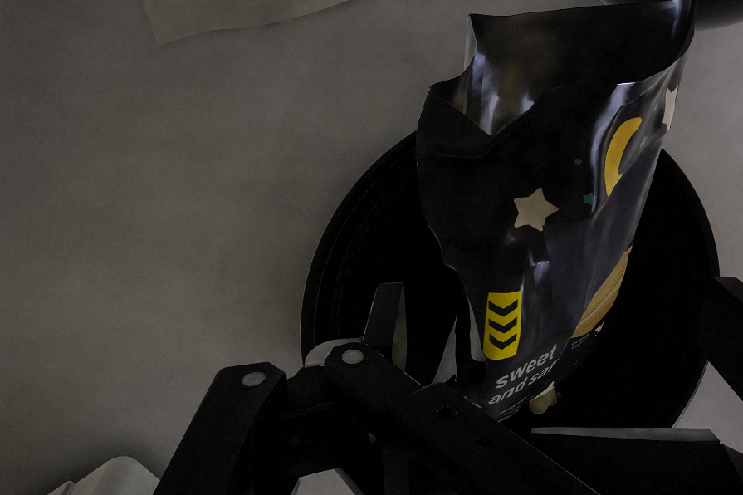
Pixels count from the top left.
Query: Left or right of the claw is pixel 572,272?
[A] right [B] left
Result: A
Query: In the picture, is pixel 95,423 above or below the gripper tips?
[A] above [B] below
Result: B
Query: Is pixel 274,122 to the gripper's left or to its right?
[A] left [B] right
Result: A
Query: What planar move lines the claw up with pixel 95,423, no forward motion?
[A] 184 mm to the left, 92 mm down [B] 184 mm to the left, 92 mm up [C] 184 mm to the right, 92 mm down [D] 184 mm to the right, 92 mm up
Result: A
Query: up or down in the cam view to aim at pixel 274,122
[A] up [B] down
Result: A
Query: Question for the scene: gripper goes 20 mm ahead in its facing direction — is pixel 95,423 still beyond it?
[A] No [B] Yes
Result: B
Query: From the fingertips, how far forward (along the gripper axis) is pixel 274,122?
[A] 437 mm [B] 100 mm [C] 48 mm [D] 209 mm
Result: B
